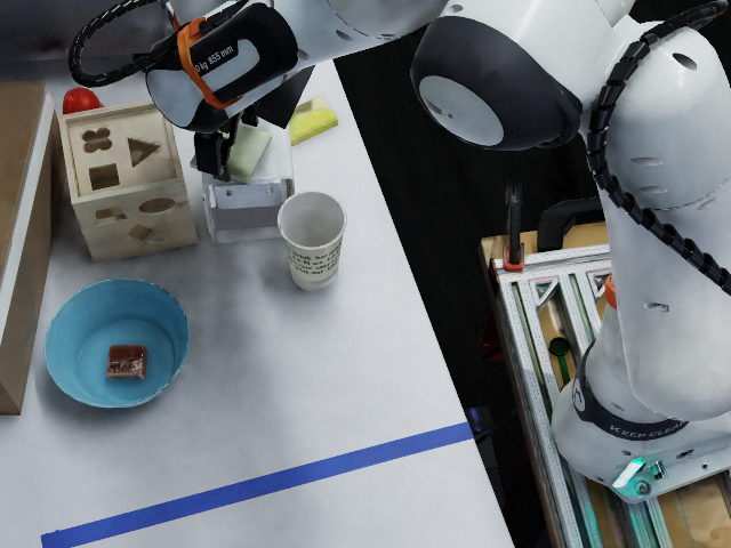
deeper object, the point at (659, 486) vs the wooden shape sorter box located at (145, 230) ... The wooden shape sorter box located at (145, 230).
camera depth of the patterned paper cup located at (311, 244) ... 1.4 m.
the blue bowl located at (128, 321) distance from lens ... 1.4 m.
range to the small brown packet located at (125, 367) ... 1.3 m.
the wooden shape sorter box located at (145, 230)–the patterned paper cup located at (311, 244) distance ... 0.2 m.
